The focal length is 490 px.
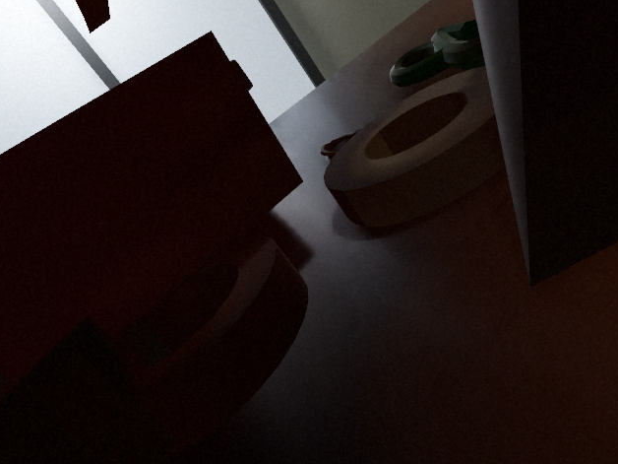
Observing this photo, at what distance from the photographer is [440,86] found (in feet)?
0.437

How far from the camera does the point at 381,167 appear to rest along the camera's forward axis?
110 mm

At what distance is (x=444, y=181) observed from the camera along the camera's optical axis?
100 mm

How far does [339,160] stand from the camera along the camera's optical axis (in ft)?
0.433

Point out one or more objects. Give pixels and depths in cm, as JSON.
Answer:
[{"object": "tape roll", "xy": [382, 177], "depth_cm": 10.4}]

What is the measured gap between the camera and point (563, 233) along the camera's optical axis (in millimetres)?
66

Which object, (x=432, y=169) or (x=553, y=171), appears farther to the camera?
(x=432, y=169)

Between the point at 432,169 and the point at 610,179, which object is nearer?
the point at 610,179

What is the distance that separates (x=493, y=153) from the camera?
0.099m

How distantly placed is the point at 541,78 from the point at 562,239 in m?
0.022

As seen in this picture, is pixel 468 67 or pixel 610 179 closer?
pixel 610 179

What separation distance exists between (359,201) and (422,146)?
0.72 inches

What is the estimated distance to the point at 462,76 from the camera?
0.129 metres

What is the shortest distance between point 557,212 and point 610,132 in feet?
0.039

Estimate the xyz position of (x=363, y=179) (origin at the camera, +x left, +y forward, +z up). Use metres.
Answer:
(-0.012, 0.110, 0.012)

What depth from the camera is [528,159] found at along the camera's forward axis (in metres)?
0.064

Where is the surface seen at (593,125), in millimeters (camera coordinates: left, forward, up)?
(-36, 61, 13)
